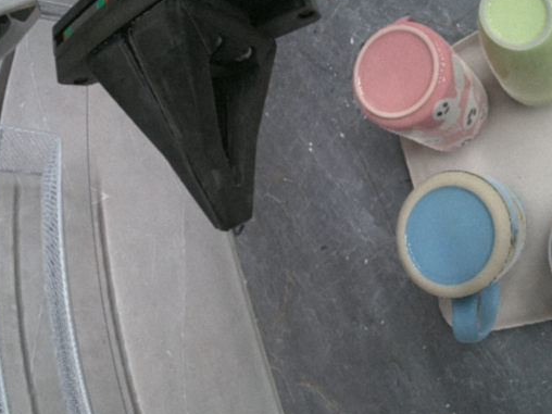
### the depth at the spot at (266, 253)?
515 millimeters

### the depth at the spot at (42, 284)?
383 millimeters

### the depth at the blue mug at (441, 245)?
211 millimeters

### the depth at the pink mug at (429, 76)?
210 millimeters

### the depth at the light green mug at (540, 27)?
158 millimeters

### the depth at the spot at (430, 47)?
205 millimeters

### Check: the spot at (500, 262) nearer than 300 millimeters to camera?
yes

